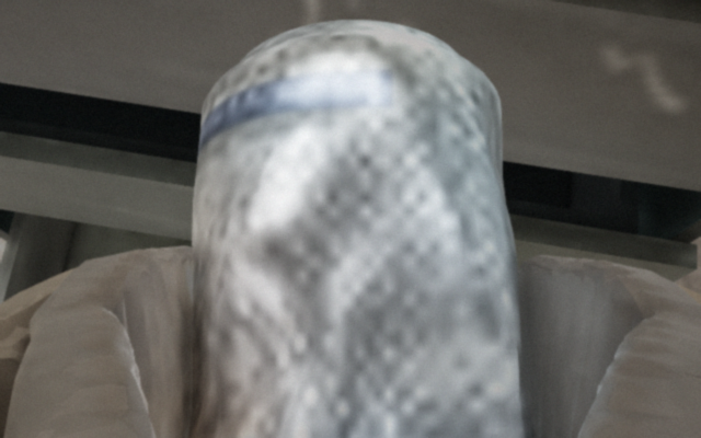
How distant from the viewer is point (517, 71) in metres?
0.267

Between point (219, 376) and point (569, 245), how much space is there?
1.239 ft

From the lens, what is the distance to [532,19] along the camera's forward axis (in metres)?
0.236

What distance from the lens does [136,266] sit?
0.085 meters

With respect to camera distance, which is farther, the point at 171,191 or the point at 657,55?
the point at 171,191

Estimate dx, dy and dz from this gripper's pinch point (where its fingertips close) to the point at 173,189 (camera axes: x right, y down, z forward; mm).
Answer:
(-113, -37, 333)

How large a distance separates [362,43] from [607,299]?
4.8cm

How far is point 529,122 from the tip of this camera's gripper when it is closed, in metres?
0.202

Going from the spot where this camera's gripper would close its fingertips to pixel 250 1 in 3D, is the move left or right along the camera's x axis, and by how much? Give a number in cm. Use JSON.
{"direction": "left", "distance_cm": 3.7}

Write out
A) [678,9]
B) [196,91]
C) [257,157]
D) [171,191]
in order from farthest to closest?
[171,191], [196,91], [678,9], [257,157]

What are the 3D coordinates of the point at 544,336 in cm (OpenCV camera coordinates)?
(2.7, 1.6, 10.0)

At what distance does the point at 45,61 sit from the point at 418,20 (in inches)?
6.83

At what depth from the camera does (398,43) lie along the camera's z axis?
0.103 meters

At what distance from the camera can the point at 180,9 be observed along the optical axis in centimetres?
26.3

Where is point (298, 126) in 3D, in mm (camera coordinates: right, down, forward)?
(-7, -13, 99)

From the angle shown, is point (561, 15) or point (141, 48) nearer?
point (561, 15)

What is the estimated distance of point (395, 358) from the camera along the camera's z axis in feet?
0.308

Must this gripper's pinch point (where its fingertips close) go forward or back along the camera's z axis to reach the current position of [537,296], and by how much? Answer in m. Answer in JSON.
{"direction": "back", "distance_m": 0.018}

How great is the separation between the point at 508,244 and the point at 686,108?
0.207m

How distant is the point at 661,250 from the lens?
445mm

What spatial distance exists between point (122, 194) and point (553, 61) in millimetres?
319

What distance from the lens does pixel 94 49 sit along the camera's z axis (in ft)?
0.990

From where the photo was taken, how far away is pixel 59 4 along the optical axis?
27.3cm

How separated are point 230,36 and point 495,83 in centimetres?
10.3

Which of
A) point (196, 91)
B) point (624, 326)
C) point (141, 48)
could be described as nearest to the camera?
point (624, 326)

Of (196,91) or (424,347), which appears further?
(196,91)

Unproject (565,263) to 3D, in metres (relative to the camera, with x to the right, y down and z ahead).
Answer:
(0.029, 0.006, 0.098)
